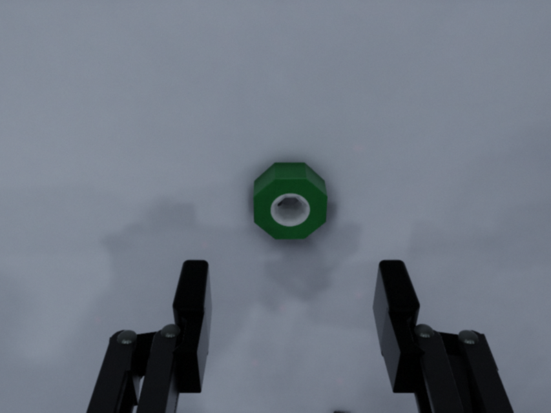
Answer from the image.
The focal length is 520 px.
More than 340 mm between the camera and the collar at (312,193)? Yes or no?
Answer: no
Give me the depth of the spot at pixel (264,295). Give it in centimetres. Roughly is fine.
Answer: I'd estimate 22 cm.
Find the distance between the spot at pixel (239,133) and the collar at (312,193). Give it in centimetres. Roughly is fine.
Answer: 3 cm or so.
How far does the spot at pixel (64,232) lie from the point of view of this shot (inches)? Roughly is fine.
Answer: Maybe 8 in.
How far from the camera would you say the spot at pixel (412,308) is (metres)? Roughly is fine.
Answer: About 0.13 m from the camera.
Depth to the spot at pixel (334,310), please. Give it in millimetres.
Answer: 229 mm from the camera.
